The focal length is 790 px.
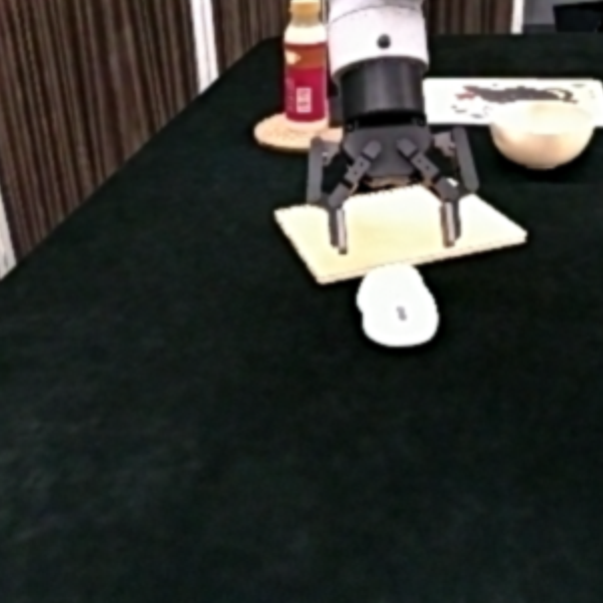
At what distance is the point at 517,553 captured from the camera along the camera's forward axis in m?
0.483

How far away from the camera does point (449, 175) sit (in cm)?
94.5

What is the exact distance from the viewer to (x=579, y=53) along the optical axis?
136.8cm

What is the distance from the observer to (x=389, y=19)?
66.7 centimetres

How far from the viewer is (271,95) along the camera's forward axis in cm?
125.8

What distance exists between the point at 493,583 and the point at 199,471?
0.194 meters

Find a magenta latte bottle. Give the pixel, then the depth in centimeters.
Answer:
(299, 87), 103.3 centimeters

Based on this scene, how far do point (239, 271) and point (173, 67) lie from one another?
1089 millimetres

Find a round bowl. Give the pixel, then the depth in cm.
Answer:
(565, 133), 89.0 cm

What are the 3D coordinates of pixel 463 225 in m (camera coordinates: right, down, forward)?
(0.163, -0.081, 0.815)

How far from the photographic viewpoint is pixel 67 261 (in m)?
0.800

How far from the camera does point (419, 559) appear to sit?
0.480 meters

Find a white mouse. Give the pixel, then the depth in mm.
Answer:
(401, 315), 652 mm

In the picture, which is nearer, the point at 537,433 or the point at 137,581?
the point at 137,581

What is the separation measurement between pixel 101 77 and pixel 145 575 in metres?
1.360

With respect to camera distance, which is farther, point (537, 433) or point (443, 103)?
point (443, 103)

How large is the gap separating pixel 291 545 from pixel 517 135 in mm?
590

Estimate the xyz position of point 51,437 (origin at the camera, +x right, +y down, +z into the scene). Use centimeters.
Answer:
(-18.4, 9.8, 57.3)

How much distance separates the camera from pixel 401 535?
49.4 cm

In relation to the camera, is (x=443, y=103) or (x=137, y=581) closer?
(x=137, y=581)
